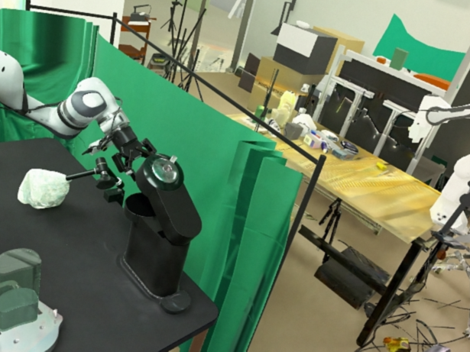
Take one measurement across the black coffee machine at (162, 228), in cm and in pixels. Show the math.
Actual span ≈ 49.1 cm
Edge pixels: (162, 154), (162, 309)
Span in pixels = 309 - 154 = 155 px
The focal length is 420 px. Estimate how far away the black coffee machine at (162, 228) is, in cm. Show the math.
Depth = focal length * actual span / span in pixels = 420 * 49.1 / 155 = 133.0 cm
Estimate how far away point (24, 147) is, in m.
1.939
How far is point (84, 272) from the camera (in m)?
1.393
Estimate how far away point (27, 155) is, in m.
1.892
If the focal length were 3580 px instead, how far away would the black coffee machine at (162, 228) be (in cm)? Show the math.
Depth = focal length * actual span / span in pixels = 3580 * 49.1 / 155 = 1134.1 cm
